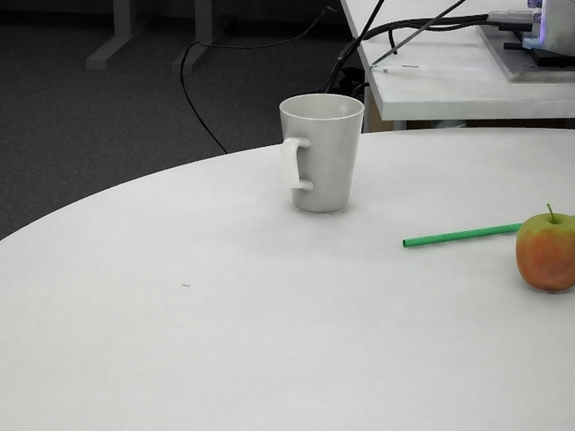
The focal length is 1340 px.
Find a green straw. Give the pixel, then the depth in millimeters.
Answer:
[479,232], 1342 millimeters

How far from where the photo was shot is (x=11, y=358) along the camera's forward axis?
111.1 cm

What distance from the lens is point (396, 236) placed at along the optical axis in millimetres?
1349

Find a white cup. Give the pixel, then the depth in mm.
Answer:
(309, 144), 1361 mm

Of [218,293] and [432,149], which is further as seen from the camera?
[432,149]

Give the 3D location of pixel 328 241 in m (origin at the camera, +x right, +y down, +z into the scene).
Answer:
(0.041, 0.026, 1.338)

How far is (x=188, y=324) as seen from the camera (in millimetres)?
1169

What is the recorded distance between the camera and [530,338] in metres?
1.15

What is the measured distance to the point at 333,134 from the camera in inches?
53.37

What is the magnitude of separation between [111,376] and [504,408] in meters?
0.32

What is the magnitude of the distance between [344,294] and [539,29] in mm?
757

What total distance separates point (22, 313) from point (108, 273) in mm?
107

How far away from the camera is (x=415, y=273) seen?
4.156 ft

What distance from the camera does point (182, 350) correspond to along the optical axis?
112.4 cm

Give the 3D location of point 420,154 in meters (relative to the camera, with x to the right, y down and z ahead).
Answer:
(0.156, -0.072, 1.576)

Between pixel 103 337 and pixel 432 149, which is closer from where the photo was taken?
pixel 103 337

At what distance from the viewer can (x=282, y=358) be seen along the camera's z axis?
43.78 inches

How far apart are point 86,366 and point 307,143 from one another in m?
0.37

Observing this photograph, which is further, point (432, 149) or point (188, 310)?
point (432, 149)
